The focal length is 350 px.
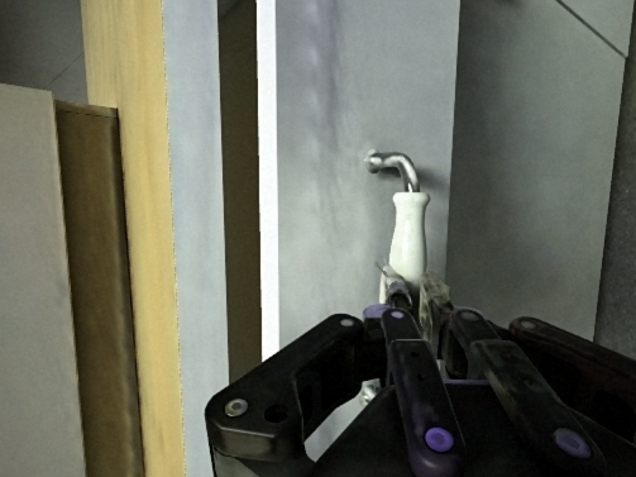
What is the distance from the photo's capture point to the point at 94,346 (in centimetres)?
33.0

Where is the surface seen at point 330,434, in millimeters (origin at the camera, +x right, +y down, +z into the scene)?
(7, 106, 185)

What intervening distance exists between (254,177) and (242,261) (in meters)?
0.12

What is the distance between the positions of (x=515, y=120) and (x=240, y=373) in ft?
1.61

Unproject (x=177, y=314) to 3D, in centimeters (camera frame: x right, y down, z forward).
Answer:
(-7.6, 4.1, 19.3)

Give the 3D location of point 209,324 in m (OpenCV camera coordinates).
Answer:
(-0.062, 0.050, 0.203)

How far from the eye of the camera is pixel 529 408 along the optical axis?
7.3 centimetres

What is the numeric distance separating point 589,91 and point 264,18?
1.999ft

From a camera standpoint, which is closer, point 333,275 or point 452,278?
point 333,275

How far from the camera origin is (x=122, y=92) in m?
0.31

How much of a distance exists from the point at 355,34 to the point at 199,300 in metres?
0.16

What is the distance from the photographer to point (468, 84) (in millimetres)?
355

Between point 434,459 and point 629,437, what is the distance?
73 millimetres

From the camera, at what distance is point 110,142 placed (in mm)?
329

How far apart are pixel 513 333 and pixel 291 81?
0.13m

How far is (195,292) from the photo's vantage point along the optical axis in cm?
19.7

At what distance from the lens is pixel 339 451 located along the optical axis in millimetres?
73

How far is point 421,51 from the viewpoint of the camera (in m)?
0.20

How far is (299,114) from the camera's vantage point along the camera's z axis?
15.7 cm

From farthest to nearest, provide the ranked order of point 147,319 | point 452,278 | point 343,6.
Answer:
point 452,278 → point 147,319 → point 343,6

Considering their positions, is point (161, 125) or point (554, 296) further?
point (554, 296)

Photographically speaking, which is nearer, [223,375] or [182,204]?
[182,204]

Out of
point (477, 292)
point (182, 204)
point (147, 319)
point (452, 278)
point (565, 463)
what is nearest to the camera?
point (565, 463)
